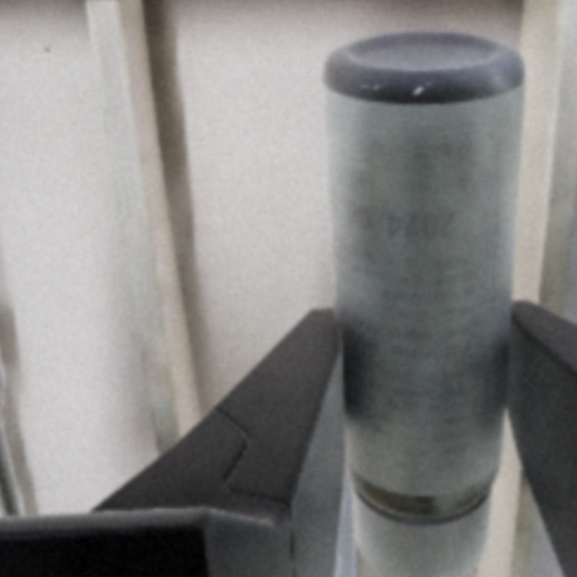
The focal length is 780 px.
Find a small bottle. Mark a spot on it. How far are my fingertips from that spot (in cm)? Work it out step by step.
Where the fingertips would meet: pixel (407, 340), depth ~ 11.2 cm
Small bottle: pixel (419, 391), depth ~ 9.7 cm
Ahead = object depth - fingertip depth = 9.7 - 11.2 = -1.5 cm
Right of the fingertips ~ 0.0 cm
Down from the fingertips ~ 0.4 cm
Straight-line distance = sqrt(ahead**2 + right**2 + down**2) = sqrt((-1.5)**2 + 0.0**2 + 0.4**2) = 1.6 cm
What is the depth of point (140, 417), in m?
0.204
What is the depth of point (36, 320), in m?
0.189
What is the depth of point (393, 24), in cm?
16.4
